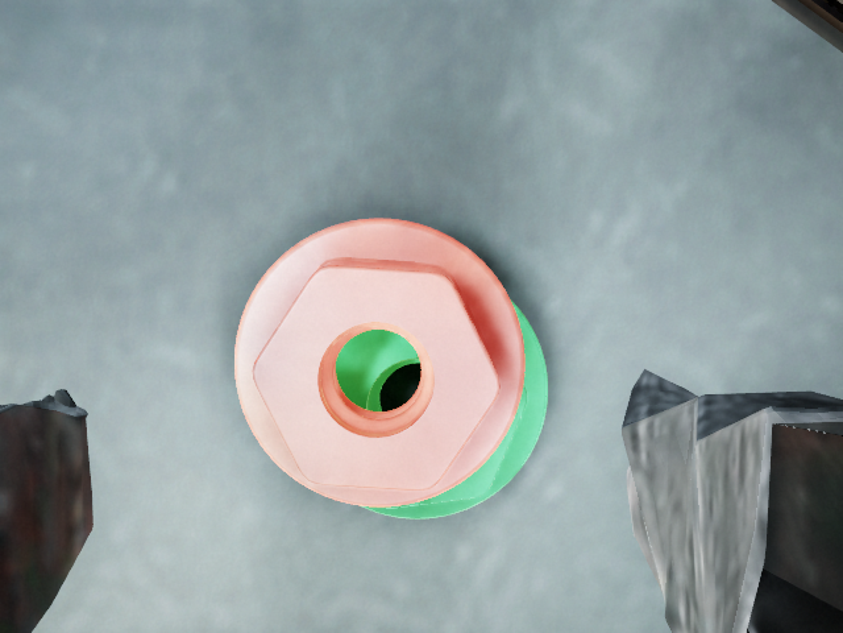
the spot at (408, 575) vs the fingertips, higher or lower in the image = lower
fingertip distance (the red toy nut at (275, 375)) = 0.7 inches
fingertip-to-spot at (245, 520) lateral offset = 0.7 inches left
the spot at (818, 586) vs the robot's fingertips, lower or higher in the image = lower
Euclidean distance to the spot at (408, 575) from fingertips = 2.0 inches
